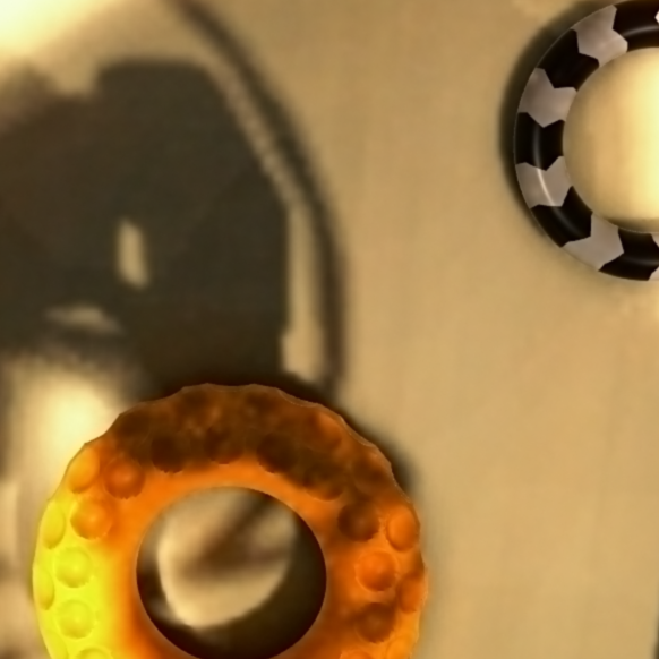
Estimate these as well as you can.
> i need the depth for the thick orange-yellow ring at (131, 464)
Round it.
22 centimetres.
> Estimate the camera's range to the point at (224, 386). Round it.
23 centimetres.
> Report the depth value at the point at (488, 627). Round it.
24 centimetres.
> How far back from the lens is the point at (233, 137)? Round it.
23 centimetres.
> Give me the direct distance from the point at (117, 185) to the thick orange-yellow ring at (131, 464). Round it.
6 centimetres.
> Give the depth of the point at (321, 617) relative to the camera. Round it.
22 centimetres.
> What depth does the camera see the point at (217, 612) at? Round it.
24 centimetres.
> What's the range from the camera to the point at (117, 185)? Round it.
23 centimetres.
